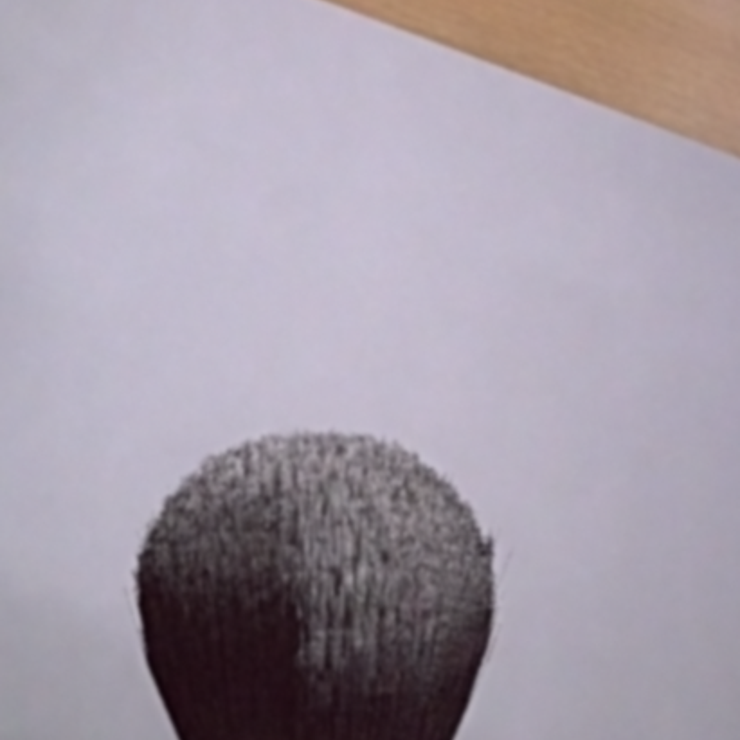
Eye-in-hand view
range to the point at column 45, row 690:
8.3 inches.
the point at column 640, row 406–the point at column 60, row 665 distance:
6.7 inches.
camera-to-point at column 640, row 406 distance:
10.7 inches.
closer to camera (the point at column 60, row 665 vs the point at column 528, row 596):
The point at column 60, row 665.
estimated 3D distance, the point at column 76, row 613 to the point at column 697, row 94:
10.9 inches.
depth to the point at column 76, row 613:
8.5 inches.
